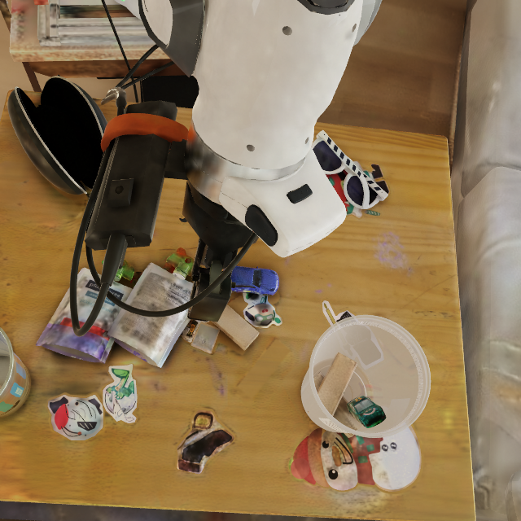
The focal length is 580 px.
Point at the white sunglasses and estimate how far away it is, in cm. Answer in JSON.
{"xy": [365, 188], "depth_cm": 76.3}
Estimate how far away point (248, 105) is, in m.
0.35
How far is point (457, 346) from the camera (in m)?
0.72
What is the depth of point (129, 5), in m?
1.10
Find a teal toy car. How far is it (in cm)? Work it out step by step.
Pixel: (363, 412)
Edges: (358, 421), (374, 402)
Span in pixels = √((374 − 358)² + (421 − 402)²) = 25 px
Physical span ≈ 2.6 cm
Depth = focal length × physical span ÷ span in pixels = 580 × 2.6 ÷ 25 = 60.3 cm
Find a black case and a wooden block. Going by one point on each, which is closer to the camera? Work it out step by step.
Black case: at (69, 109), depth ≈ 77.2 cm
Wooden block: at (240, 332), depth ≈ 67.8 cm
Depths: 67.8 < 77.2
Closer to the camera: wooden block
